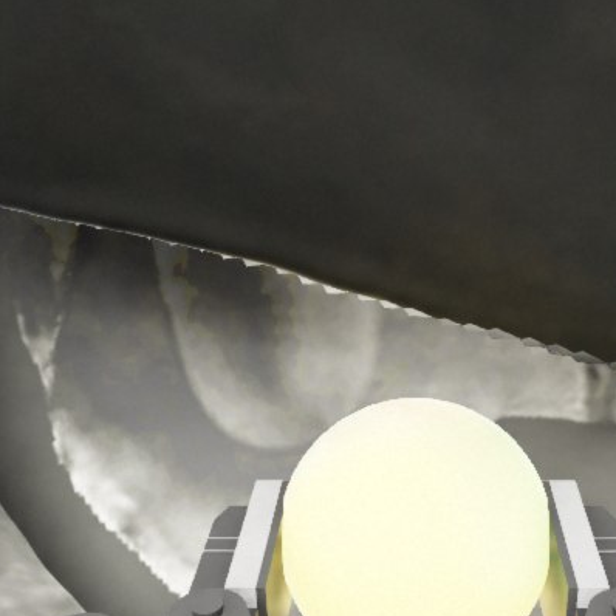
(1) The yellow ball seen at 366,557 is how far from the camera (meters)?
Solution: 0.156 meters.
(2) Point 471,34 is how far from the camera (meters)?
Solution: 0.163 meters.
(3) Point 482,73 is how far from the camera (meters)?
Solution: 0.165 meters.
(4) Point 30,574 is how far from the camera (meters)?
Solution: 0.232 meters.
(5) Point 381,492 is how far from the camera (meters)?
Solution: 0.158 meters.
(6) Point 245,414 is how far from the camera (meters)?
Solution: 0.266 meters.
